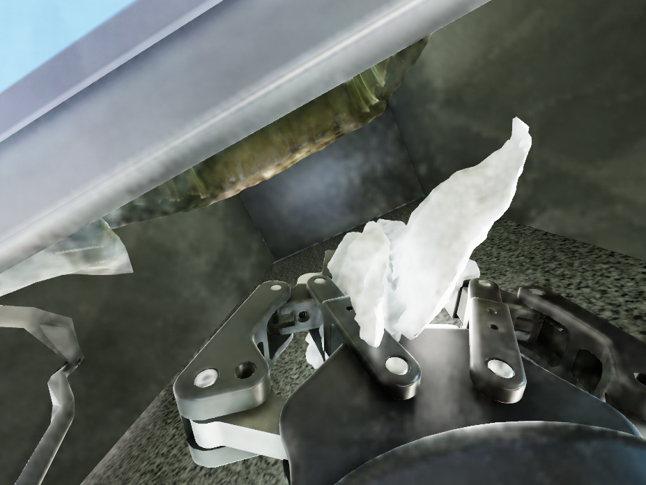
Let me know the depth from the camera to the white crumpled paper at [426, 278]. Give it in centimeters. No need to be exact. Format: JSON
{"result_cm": 8}

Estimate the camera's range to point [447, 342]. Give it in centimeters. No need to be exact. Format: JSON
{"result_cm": 8}

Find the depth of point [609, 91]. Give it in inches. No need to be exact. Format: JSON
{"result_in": 5}

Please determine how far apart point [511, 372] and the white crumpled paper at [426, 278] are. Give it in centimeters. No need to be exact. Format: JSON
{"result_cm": 3}

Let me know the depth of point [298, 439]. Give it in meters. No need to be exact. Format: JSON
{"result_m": 0.06}

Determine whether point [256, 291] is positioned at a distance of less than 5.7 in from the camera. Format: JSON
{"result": true}

